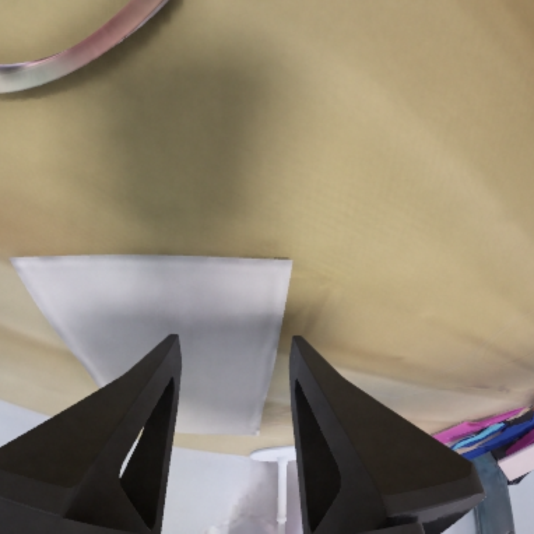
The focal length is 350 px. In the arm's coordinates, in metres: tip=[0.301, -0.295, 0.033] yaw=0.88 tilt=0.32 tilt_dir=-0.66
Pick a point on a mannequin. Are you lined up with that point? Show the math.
Mannequin: pixel (276, 455)
Where the gripper would land: (235, 328)
Error right in the picture ≈ 0.035 m
Error up in the picture ≈ -0.218 m
Picture right, in the arm's axes = (cos(yaw), sin(yaw)) = (cos(0.88), sin(0.88)) = (0.637, 0.771)
Picture up, in the arm's axes = (-sin(yaw), cos(yaw)) = (-0.771, 0.637)
Move = error right × picture right + error up × picture up = 0.035 × (0.637, 0.771) + (-0.218) × (-0.771, 0.637) = (0.190, -0.112) m
Goal = tip + move = (0.301, -0.295) + (0.190, -0.112) = (0.491, -0.407) m
Length of the move = √(0.190² + (-0.112)²) = 0.221 m
Lined up (within 0.02 m)? 0.221 ≥ 0.02, so no
